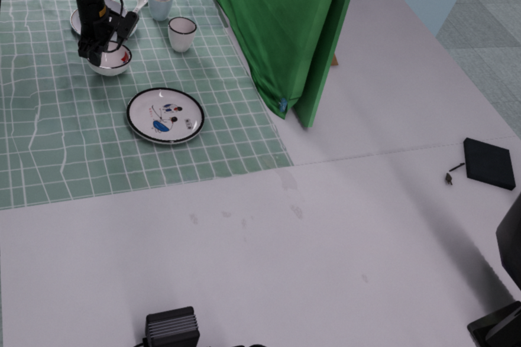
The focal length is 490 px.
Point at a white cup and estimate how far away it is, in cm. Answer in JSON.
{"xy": [183, 37], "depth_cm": 130.5}
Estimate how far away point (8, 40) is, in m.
1.26
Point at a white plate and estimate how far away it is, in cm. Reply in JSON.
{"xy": [168, 110], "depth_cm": 120.7}
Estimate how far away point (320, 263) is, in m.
1.03
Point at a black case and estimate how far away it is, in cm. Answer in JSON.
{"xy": [486, 163], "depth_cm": 129.9}
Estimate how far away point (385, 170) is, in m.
1.24
